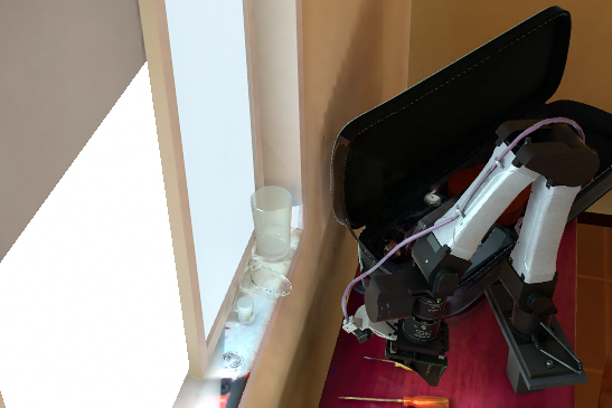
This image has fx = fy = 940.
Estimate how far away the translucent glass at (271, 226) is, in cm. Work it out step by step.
Physical span ≈ 12.6 cm
Edges: (271, 185), (271, 259)
Span in the image = 259 - 185 = 74 px
Distance from the camera = focal length · physical span / span in the image = 940 · 12.6 / 74 = 160.1 cm
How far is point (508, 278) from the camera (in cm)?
153.2
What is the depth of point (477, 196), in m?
1.39
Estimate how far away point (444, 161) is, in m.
2.07
